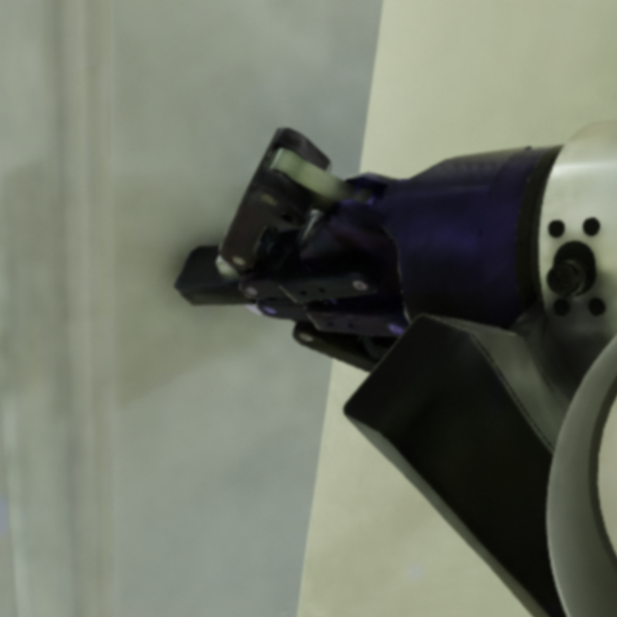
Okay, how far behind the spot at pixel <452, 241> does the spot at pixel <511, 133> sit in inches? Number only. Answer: 17.5
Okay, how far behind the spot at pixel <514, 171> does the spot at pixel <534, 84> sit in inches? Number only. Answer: 16.8
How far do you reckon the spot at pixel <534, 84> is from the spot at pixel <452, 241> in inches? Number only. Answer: 17.9
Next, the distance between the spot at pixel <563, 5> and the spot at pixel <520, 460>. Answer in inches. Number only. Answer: 19.6
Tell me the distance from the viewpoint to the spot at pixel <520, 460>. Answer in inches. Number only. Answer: 14.3
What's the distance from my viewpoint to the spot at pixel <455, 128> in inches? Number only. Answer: 32.2
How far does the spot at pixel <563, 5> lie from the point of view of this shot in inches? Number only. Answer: 31.3
